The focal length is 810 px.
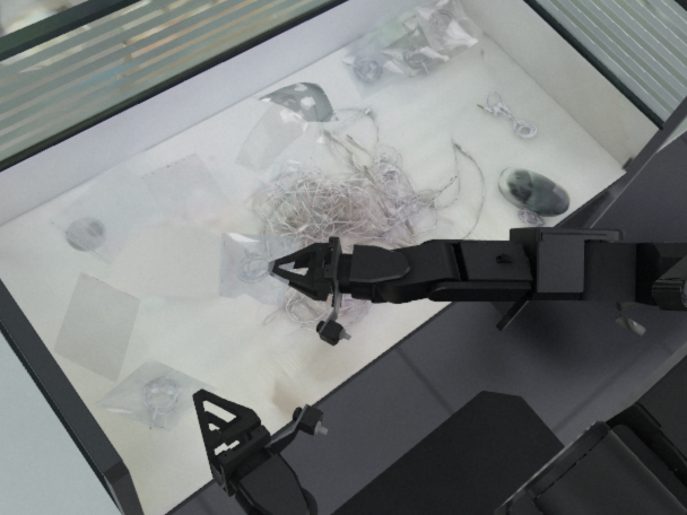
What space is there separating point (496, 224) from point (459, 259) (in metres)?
0.274

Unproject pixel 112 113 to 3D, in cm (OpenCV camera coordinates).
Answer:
(-34.0, -21.2, 120.0)

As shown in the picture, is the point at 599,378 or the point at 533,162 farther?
the point at 599,378

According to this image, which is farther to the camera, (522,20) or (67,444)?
(522,20)

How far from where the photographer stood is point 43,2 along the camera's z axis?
138.2 cm

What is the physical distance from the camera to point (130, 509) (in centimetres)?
90.0

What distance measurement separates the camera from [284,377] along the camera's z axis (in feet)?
3.935

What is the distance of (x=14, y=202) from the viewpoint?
1.217 metres

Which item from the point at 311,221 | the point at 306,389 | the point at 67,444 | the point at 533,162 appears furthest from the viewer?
the point at 533,162

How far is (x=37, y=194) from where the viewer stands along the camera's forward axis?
1241mm

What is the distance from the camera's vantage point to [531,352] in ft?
6.928

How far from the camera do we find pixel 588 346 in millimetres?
2146

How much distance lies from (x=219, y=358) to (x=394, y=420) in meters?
0.868

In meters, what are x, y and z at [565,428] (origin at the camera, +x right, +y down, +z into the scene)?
(0.555, 0.428, 2.030)

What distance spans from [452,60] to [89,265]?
766mm

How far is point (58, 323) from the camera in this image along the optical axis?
1185 millimetres

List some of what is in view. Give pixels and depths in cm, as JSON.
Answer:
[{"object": "filled zip bag", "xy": [251, 267], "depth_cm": 115.0}, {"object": "empty clear bag", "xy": [176, 181], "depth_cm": 132.1}]

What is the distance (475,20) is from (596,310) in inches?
37.91
